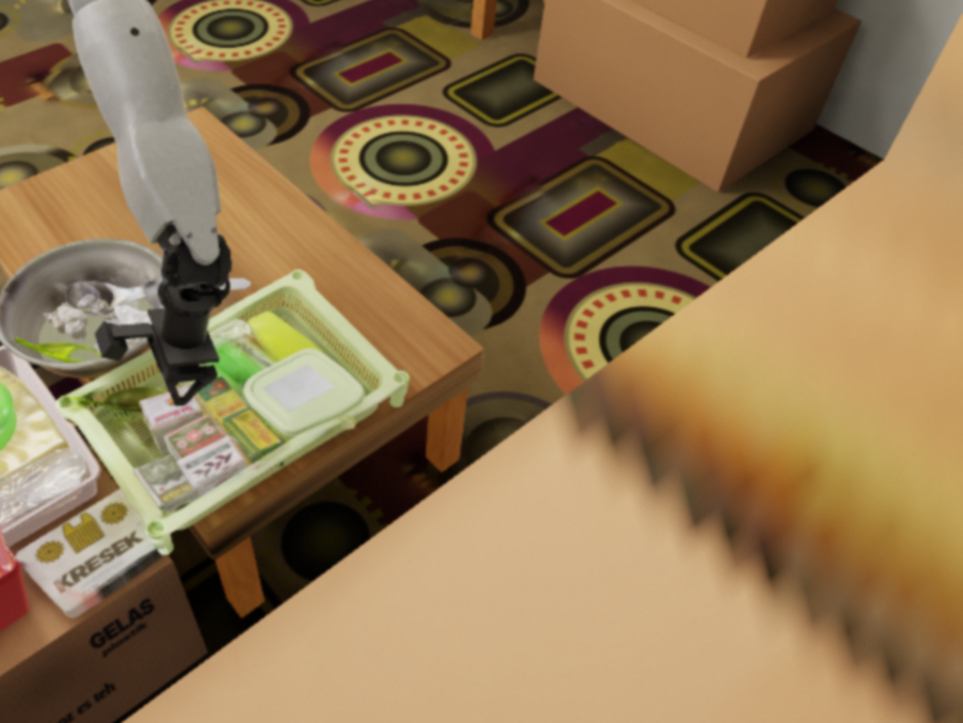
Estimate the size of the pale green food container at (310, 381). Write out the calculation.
Real size ≈ 13.6 cm
Edge pixels: (259, 414), (345, 371)
Size in the image = sqrt((345 - 259)^2 + (414 - 371)^2) = 96 px
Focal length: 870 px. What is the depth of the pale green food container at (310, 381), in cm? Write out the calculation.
Distance = focal length * real size / size in the image = 870 * 13.6 / 96 = 123.2 cm
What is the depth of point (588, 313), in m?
1.838
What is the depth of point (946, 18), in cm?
195.3
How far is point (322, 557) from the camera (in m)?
1.452
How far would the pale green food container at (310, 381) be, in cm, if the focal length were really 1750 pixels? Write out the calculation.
Distance = focal length * real size / size in the image = 1750 * 13.6 / 96 = 247.9 cm
